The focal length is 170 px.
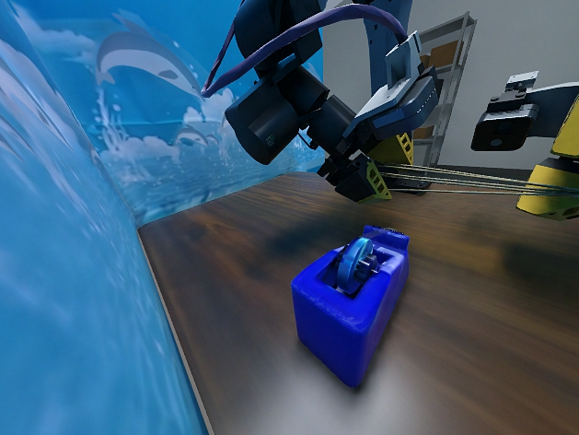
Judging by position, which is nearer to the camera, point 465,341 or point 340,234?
point 465,341

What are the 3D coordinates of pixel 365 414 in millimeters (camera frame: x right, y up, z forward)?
(50, -130, 112)

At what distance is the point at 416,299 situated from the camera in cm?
17.8

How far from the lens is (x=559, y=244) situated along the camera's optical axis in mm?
221

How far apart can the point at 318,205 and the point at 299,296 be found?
31.3cm

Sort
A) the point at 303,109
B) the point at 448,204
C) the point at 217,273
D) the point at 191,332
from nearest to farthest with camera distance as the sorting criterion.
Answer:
the point at 191,332, the point at 303,109, the point at 217,273, the point at 448,204

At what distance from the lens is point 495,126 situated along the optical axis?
0.660 feet

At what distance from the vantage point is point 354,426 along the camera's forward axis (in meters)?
0.11

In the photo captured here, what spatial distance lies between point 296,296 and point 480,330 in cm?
16.6

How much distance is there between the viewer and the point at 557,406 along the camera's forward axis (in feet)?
0.35

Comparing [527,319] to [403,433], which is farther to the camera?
[527,319]

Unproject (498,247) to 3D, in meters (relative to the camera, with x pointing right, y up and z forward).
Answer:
(0.275, -0.040, 0.228)

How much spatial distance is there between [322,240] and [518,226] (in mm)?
293

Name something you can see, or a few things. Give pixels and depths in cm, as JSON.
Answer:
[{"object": "blue tape dispenser", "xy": [319, 301], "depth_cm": 10.8}, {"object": "tape roll", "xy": [353, 275], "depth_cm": 12.7}]

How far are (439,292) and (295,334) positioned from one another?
0.16 meters

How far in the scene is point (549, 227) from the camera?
0.828 ft

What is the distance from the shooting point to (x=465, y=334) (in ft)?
0.48

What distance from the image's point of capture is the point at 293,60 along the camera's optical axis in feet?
0.58
